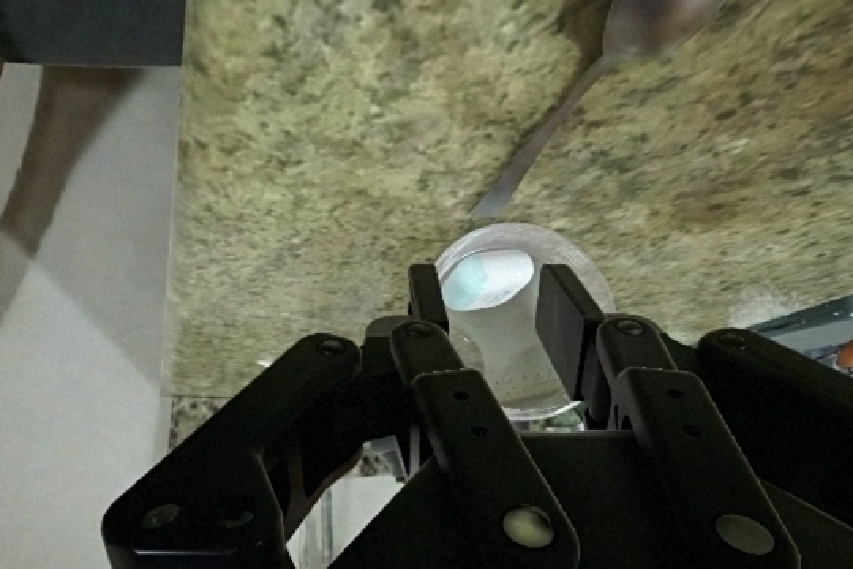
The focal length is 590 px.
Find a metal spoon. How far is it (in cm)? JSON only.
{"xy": [629, 32], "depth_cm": 17.0}
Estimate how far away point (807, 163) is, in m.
0.268
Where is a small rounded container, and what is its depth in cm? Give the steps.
Pixel: (495, 282)
Edge pixels: (442, 286), (533, 273)
Span in pixels = √((533 - 442)² + (286 - 273)²) = 92 px
Real span ≈ 5.3 cm
Distance = focal length · real span / span in pixels = 590 · 5.3 / 92 = 34.0 cm
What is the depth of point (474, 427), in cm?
8.8
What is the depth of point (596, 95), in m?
0.218
